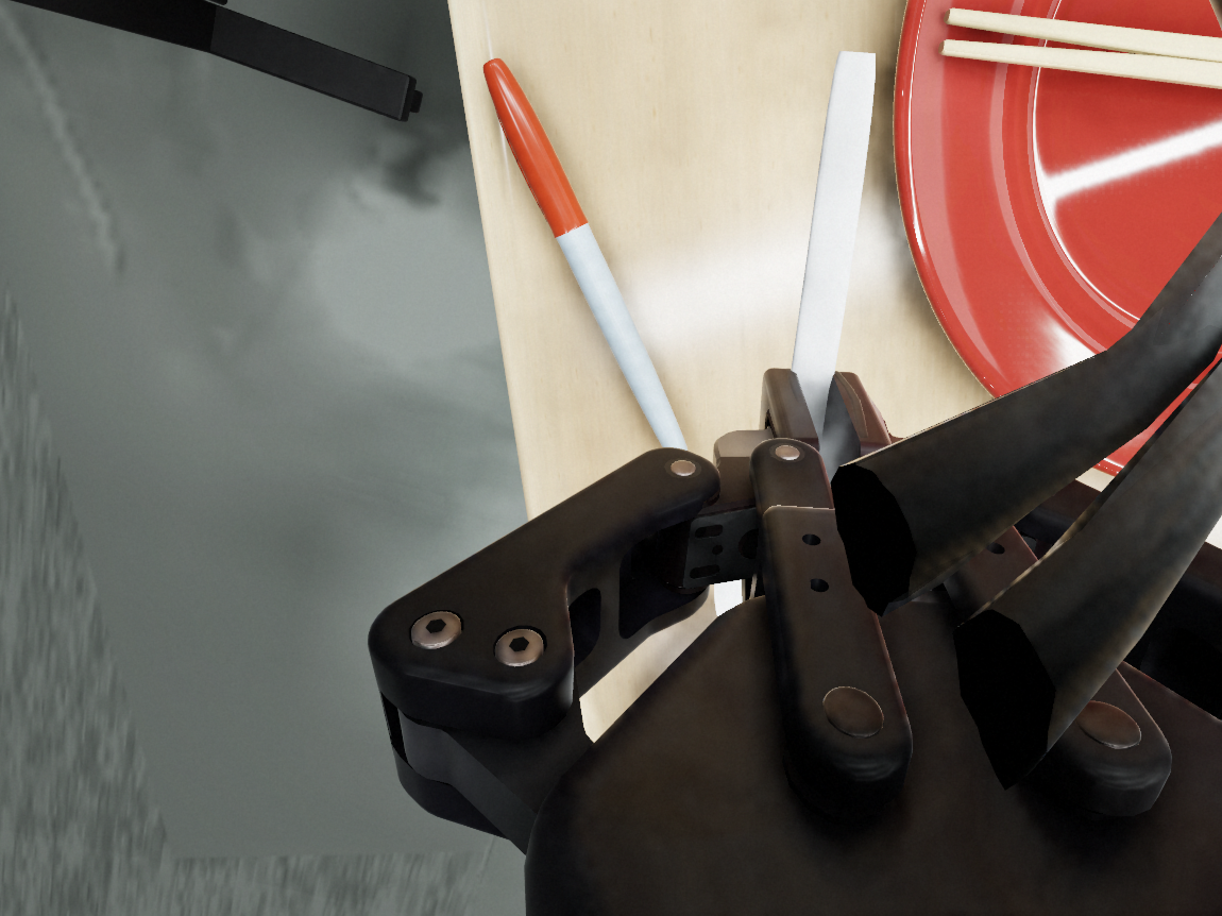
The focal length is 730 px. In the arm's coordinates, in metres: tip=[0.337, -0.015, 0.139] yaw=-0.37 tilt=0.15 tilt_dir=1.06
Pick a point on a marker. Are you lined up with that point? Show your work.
Marker: pixel (633, 361)
Where the gripper would land: (758, 331)
Gap right in the image ~ -0.042 m
Gap up in the image ~ -0.010 m
Image right, in the arm's axes = (cos(yaw), sin(yaw)) = (cos(-0.37), sin(-0.37)) = (0.932, -0.362)
Image up, in the arm's axes = (-sin(yaw), cos(yaw)) = (0.362, 0.932)
Move = gap right * image right + gap up * image up = -0.042 * (0.932, -0.362) + (-0.010) * (0.362, 0.932) = (-0.043, 0.006) m
Goal = tip + move = (0.337, -0.015) + (-0.043, 0.006) = (0.294, -0.009) m
Distance to move = sqrt((-0.043)**2 + 0.006**2) = 0.043 m
Lined up (within 0.02 m)? 0.043 >= 0.02, so no
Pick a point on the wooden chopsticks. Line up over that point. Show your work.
Wooden chopsticks: pixel (1181, 68)
Where the gripper would land: (758, 331)
Gap right in the image ~ 0.106 m
Gap up in the image ~ 0.085 m
Image right, in the arm's axes = (cos(yaw), sin(yaw)) = (cos(-0.37), sin(-0.37)) = (0.932, -0.362)
Image up, in the arm's axes = (-sin(yaw), cos(yaw)) = (0.362, 0.932)
Move = gap right * image right + gap up * image up = 0.106 * (0.932, -0.362) + 0.085 * (0.362, 0.932) = (0.130, 0.041) m
Goal = tip + move = (0.337, -0.015) + (0.130, 0.041) = (0.467, 0.026) m
Distance to move = sqrt(0.130**2 + 0.041**2) = 0.136 m
Lined up before the move (within 0.02 m)? 0.136 >= 0.02, so no
